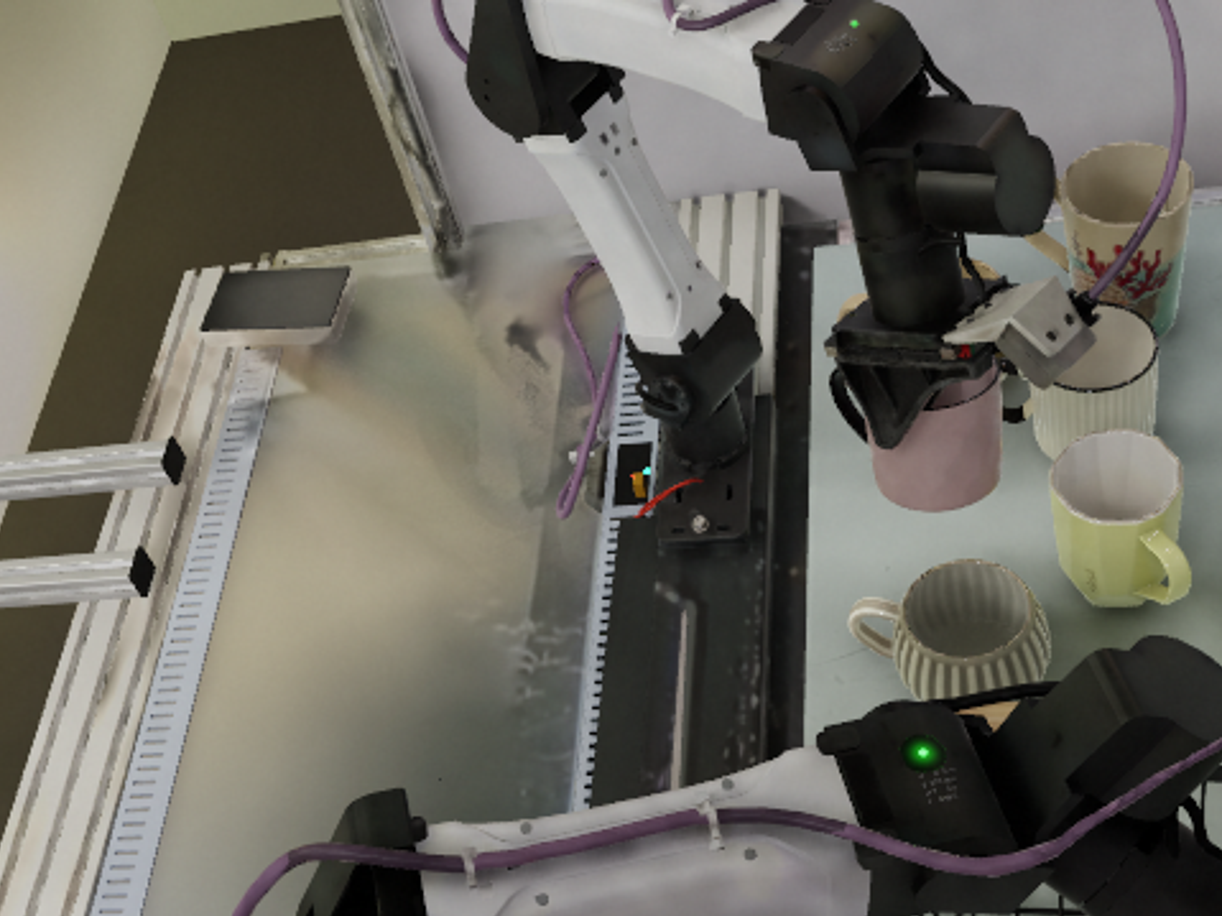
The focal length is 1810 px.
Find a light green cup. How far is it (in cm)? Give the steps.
Pixel: (1136, 473)
Edges: (1112, 429), (1125, 606)
Apparent size = sqrt((1125 - 1112)^2 + (606 - 429)^2) = 177 px
Real size: about 12.5 cm
Depth = focal length * real size / apparent size = 1810 * 12.5 / 177 = 127.8 cm
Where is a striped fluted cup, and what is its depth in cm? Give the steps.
Pixel: (986, 634)
Edges: (867, 645), (1043, 611)
Apparent size = sqrt((1043 - 867)^2 + (645 - 611)^2) = 179 px
Real size: about 12.6 cm
Depth = focal length * real size / apparent size = 1810 * 12.6 / 179 = 127.4 cm
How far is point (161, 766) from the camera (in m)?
1.389
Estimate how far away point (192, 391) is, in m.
1.674
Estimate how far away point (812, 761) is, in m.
0.750
